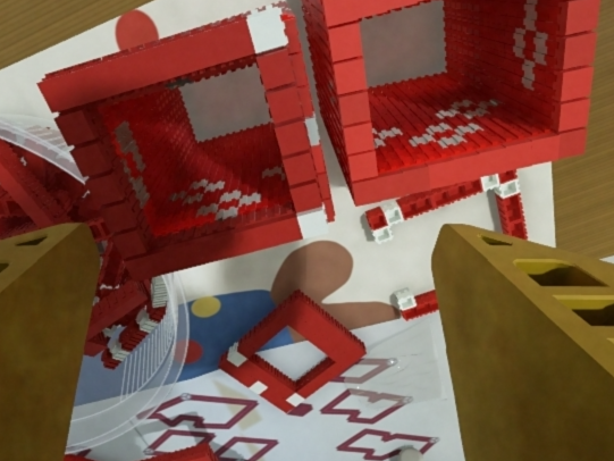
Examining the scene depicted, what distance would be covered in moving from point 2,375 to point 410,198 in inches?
7.06

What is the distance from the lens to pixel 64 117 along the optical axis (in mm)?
88

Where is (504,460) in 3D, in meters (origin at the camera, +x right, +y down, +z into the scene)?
(0.032, 0.038, 0.075)

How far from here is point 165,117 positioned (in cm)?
14.8

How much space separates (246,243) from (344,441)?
24.5 cm

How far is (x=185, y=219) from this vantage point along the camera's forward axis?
0.403 ft

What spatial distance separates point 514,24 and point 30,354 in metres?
0.146

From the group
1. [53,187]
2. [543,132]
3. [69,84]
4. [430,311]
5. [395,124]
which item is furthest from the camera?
[430,311]

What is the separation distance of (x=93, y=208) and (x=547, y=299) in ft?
0.550

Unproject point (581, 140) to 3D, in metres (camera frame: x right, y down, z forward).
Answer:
(0.073, -0.025, 0.114)

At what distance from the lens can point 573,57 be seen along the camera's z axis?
0.103m

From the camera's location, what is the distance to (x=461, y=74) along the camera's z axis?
166mm

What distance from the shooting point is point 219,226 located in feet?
0.365

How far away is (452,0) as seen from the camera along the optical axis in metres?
0.158

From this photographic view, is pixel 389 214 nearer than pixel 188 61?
No

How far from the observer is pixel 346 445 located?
12.04 inches

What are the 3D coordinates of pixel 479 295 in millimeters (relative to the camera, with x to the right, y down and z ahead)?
(32, 12, 82)

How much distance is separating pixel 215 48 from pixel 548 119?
0.091m

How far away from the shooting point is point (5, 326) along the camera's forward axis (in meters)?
0.062

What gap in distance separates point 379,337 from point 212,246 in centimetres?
17.4

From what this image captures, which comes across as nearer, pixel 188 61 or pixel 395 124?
pixel 188 61

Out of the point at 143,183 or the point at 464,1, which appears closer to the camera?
the point at 143,183

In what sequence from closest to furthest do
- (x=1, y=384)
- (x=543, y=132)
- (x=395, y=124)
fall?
1. (x=1, y=384)
2. (x=543, y=132)
3. (x=395, y=124)
